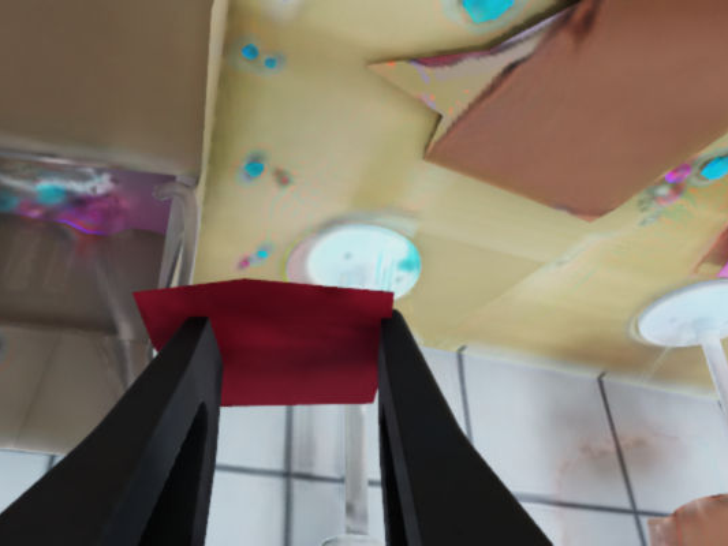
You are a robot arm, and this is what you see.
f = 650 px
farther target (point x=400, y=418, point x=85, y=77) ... Point x=85, y=77.
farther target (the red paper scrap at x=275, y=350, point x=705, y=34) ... Point x=705, y=34.
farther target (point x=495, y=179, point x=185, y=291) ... Point x=495, y=179.
